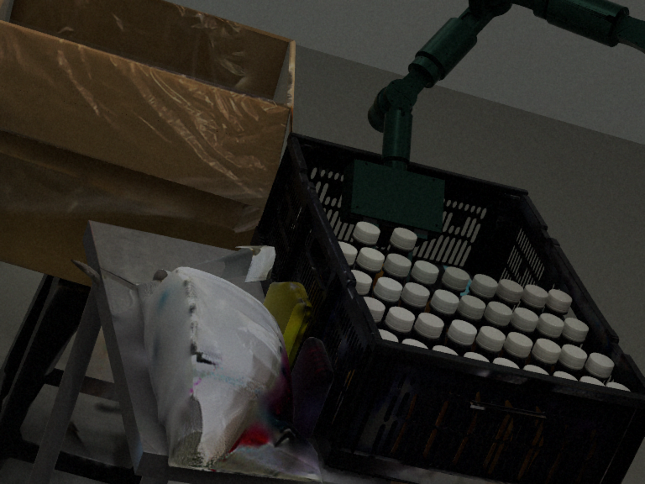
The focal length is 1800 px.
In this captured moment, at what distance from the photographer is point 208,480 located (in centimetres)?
225.2

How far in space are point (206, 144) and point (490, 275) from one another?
63.3 centimetres

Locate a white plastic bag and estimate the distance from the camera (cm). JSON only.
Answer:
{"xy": [197, 339], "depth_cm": 227.1}

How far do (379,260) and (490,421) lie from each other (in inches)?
11.86

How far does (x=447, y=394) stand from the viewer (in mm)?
2305

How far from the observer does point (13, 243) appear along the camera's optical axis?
3.365m

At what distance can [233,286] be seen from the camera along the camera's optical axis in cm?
241.8

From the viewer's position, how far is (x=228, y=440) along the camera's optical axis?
2241mm

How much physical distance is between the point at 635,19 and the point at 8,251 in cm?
128.2

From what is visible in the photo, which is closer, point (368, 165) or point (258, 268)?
point (258, 268)

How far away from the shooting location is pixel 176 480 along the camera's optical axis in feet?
7.353

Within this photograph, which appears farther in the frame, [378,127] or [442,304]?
[378,127]

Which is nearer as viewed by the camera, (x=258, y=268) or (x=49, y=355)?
(x=258, y=268)

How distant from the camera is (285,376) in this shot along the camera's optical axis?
233.7 centimetres

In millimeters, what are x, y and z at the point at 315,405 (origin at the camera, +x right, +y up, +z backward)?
(-9, -213, -2339)

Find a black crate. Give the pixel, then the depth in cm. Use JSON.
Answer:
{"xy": [295, 252], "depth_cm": 263.1}

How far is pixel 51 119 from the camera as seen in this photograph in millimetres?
3221

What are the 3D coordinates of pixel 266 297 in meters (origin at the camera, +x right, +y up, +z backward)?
(-0.080, -0.079, -2.588)
